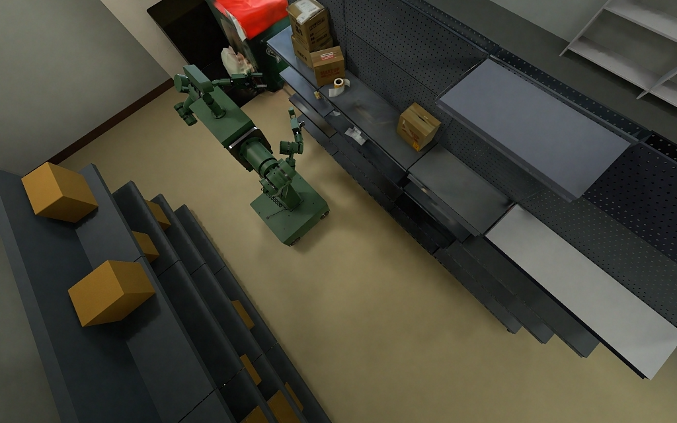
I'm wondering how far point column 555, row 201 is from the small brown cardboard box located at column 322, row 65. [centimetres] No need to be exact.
155
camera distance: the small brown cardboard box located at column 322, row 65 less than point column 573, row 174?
no
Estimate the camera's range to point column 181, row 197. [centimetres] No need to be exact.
269
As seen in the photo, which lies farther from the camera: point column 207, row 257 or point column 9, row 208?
point column 207, row 257
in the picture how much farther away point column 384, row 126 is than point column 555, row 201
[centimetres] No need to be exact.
41
